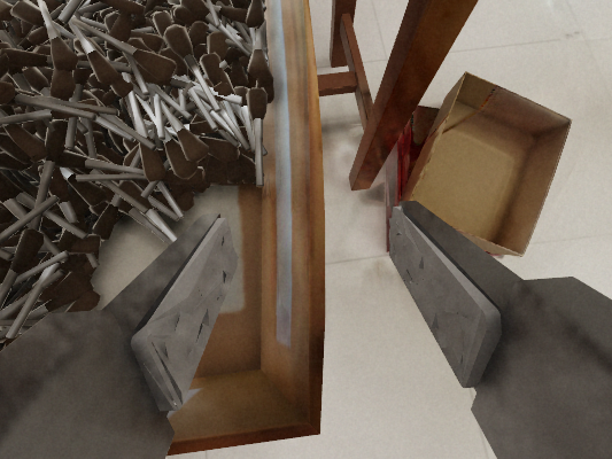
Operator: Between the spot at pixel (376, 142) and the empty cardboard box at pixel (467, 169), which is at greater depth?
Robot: The empty cardboard box at pixel (467, 169)
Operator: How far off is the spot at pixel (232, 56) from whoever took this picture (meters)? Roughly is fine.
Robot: Around 0.13 m
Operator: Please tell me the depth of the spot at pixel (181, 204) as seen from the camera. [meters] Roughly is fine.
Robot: Around 0.12 m
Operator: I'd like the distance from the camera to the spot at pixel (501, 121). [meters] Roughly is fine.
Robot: Around 0.60 m
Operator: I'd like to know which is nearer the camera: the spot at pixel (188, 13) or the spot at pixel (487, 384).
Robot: The spot at pixel (487, 384)
